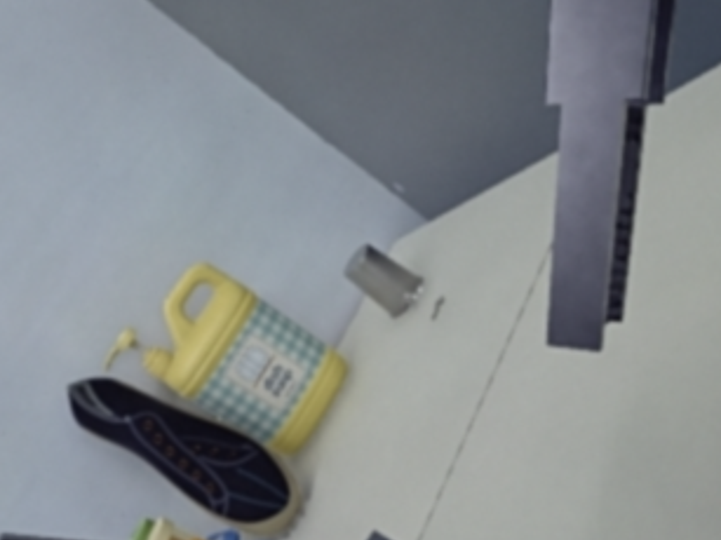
| farther item, pixel (543, 529) vs the silver metal cup at pixel (400, 294) | The silver metal cup at pixel (400, 294). |
| distance the silver metal cup at pixel (400, 294) to the yellow detergent bottle at pixel (217, 355) | 8.7 inches. |
| farther from viewpoint the yellow detergent bottle at pixel (217, 355) vs pixel (536, 449) | The yellow detergent bottle at pixel (217, 355). |
| camera-to-pixel (553, 449) distance | 16.9 inches. |
| farther target (pixel (344, 146), pixel (705, 489)) | Pixel (344, 146). |
| real distance pixel (543, 529) to pixel (344, 146) | 28.2 inches. |
